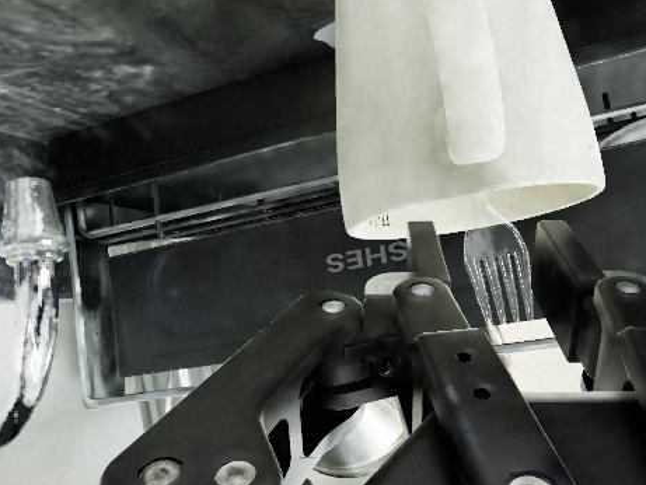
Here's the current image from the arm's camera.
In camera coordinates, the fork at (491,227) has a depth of 10.0 inches.
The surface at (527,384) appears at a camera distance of 17.3 inches.
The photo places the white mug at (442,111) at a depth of 7.0 inches.
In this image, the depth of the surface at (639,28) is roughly 9.9 inches.
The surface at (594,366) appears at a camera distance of 4.9 inches.
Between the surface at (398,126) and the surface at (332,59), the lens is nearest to the surface at (398,126).
